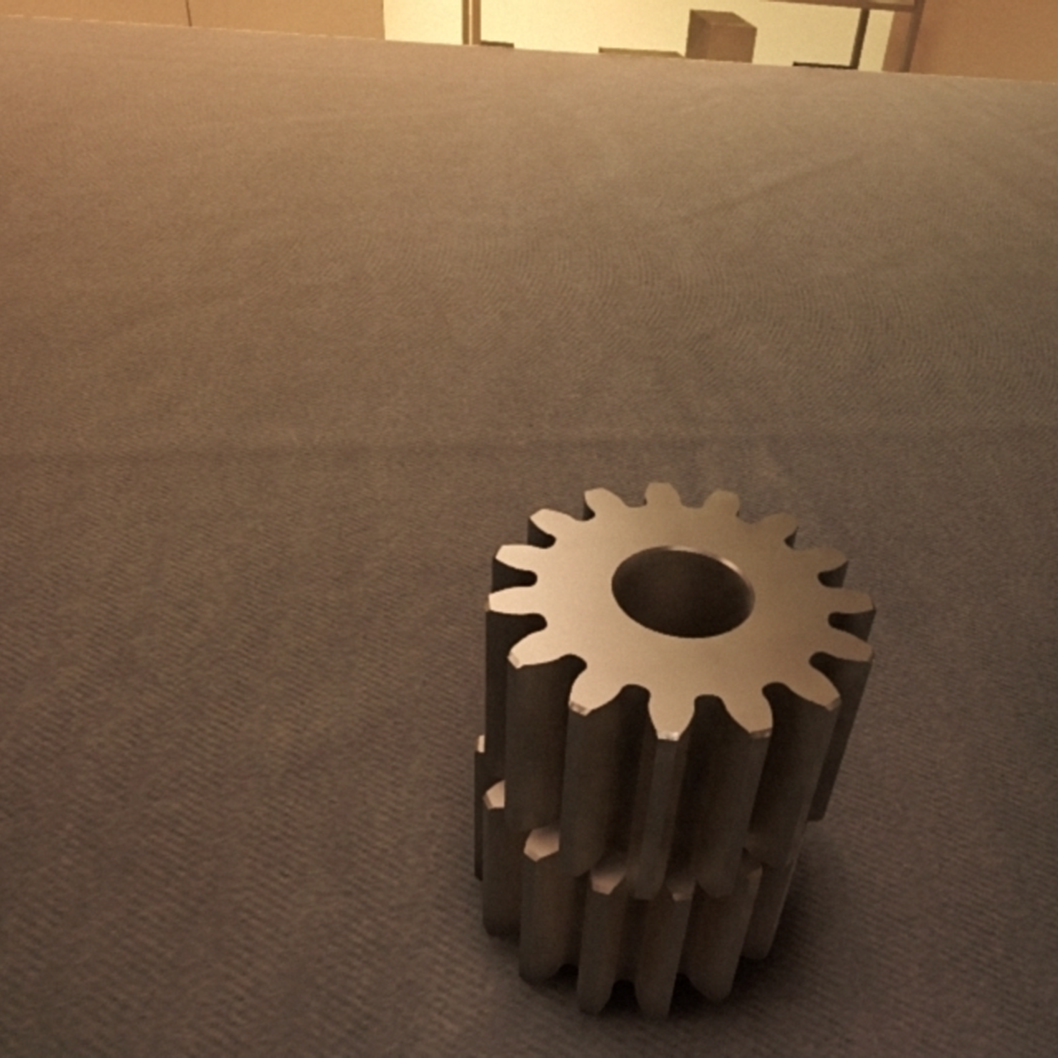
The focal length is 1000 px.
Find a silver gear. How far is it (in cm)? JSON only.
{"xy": [650, 724], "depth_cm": 9.2}
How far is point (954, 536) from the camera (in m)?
0.21
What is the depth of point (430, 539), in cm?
19.5
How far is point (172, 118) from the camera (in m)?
0.40
